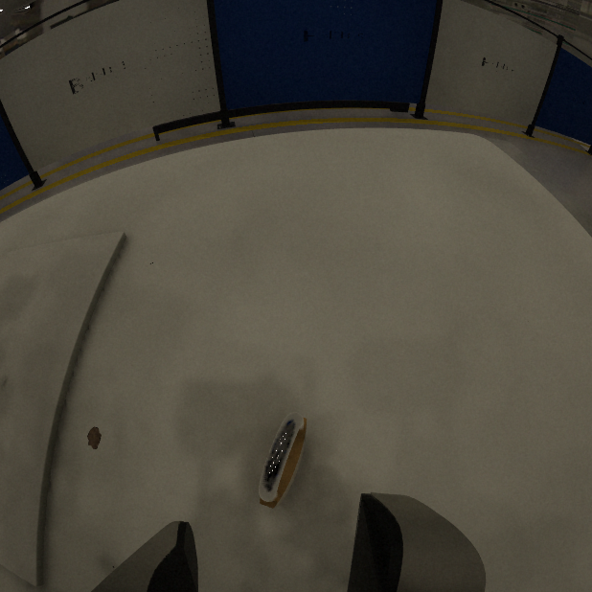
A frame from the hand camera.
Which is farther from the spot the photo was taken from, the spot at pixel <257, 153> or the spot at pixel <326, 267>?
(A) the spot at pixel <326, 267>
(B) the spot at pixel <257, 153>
B
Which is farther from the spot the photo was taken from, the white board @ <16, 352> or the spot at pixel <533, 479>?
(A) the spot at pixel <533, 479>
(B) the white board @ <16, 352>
B
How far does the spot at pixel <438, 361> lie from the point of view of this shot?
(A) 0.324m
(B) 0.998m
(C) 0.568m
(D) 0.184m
D
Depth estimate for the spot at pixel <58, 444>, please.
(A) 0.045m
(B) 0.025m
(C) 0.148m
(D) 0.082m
C
